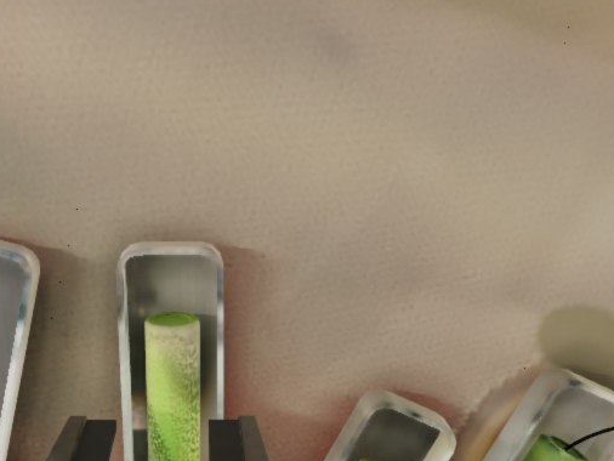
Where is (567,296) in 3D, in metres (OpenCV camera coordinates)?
(0.072, 0.019, 0.212)

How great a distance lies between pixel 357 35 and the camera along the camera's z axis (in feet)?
0.620

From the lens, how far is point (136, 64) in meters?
0.183

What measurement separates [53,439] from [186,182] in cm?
8.7

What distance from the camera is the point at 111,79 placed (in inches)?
7.18

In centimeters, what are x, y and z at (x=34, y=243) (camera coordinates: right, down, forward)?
(-7.5, 0.3, 18.8)

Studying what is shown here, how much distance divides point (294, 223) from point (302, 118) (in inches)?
1.10

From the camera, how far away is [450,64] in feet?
0.635

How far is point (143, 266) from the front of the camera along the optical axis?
7.43 inches

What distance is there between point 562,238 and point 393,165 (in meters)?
0.052

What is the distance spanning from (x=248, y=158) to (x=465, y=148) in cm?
5.7

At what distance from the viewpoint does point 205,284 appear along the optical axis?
19.2cm

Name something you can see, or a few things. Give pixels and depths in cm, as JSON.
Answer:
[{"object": "green battery", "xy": [182, 392], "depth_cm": 18.3}]

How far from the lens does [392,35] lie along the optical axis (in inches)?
7.49

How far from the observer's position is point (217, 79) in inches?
7.33

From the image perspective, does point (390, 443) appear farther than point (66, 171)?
Yes
